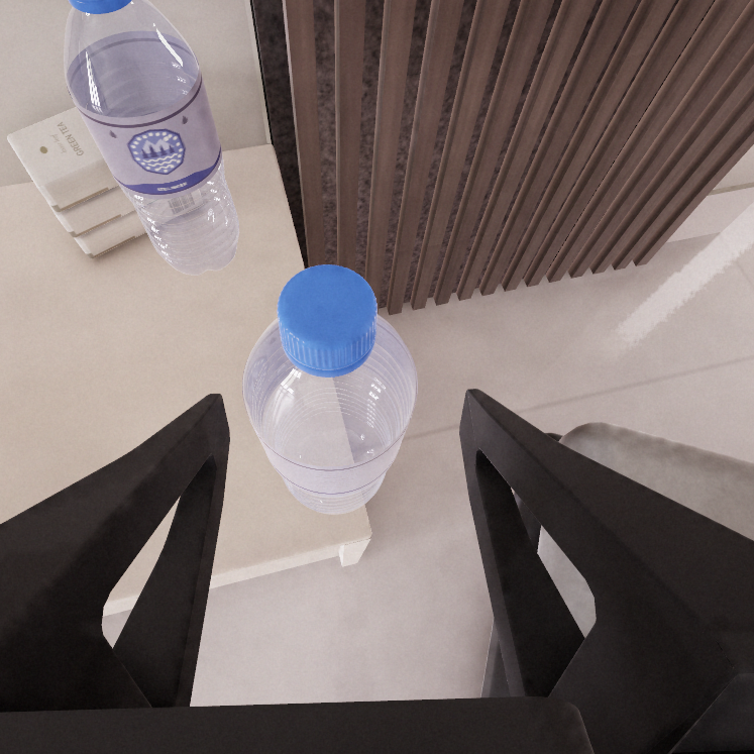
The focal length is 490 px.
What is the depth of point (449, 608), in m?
0.548
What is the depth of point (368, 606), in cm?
54.7
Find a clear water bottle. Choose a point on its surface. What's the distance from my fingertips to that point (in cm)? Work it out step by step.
Where the fingertips would meet: at (344, 411), depth ≈ 11.9 cm
Clear water bottle: at (359, 422), depth ≈ 16.2 cm
Forward = object depth - fingertip depth = 16.2 - 11.9 = 4.3 cm
Right of the fingertips ≈ 0.4 cm
Down from the fingertips ≈ 0.6 cm
Straight-line distance = sqrt(forward^2 + right^2 + down^2) = sqrt(4.3^2 + 0.4^2 + 0.6^2) = 4.4 cm
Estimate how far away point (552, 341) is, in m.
0.684
